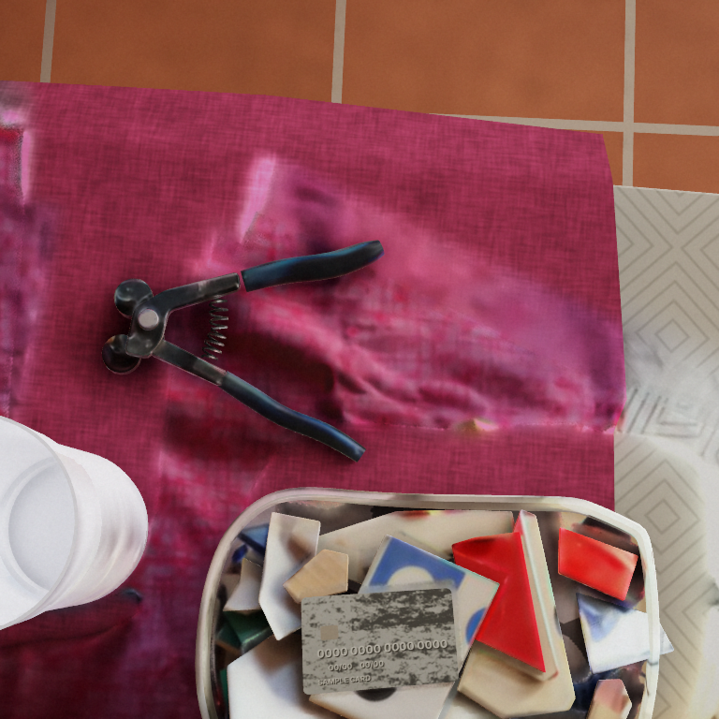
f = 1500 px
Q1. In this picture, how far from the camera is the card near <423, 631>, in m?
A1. 0.810 m

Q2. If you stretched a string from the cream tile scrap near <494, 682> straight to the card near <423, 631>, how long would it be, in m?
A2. 0.049 m

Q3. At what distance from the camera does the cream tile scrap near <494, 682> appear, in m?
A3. 0.814 m

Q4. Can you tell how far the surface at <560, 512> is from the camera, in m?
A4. 0.850 m

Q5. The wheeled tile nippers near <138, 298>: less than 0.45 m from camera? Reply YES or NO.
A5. NO

